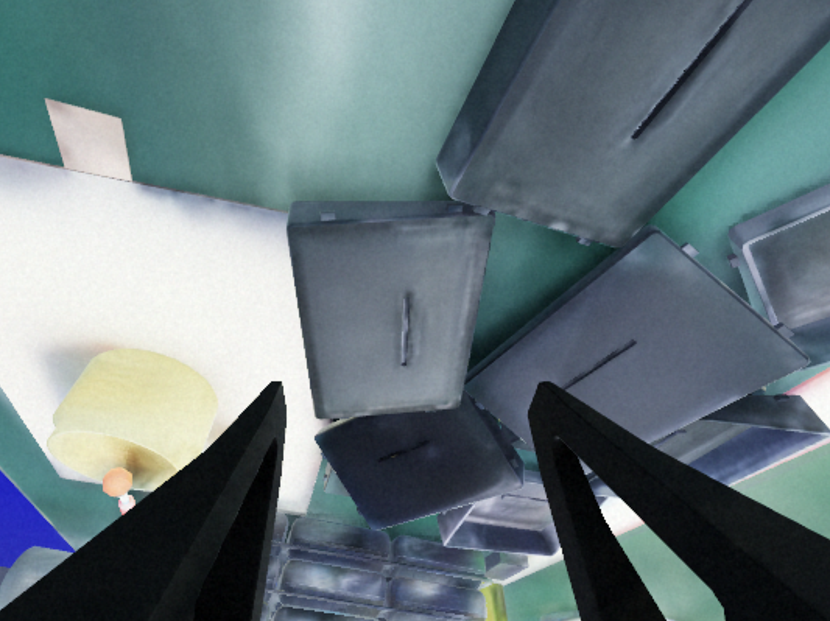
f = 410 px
Please report the left/right offset of the grey cover located at [379, 262] from the gripper.

8 mm to the left

Please report the left/right offset of the surface at [161, 228] from the gripper.
(1) 76 mm to the right (2) 76 mm to the left

2

Please report the left/right offset of the surface at [47, 408] from the gripper.
(1) 180 mm to the left (2) 180 mm to the right

1

